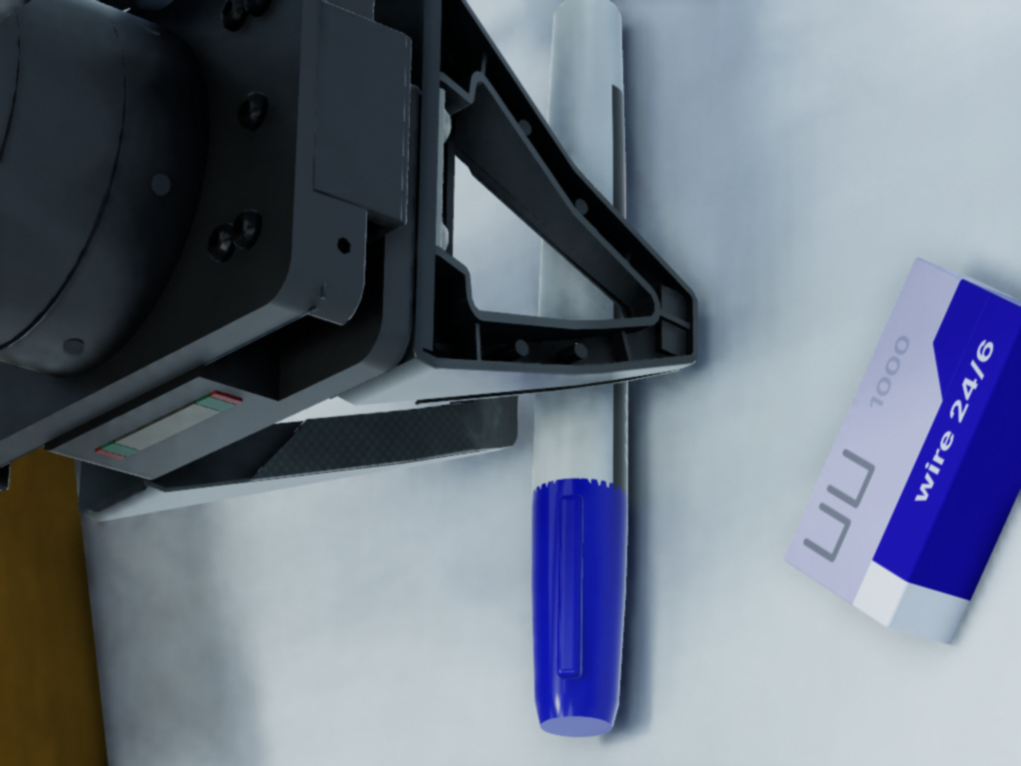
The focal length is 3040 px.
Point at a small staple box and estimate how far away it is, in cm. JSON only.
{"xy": [933, 424], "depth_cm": 45.0}
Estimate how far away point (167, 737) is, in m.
0.623
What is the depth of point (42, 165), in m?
0.435
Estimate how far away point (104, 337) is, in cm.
45.4
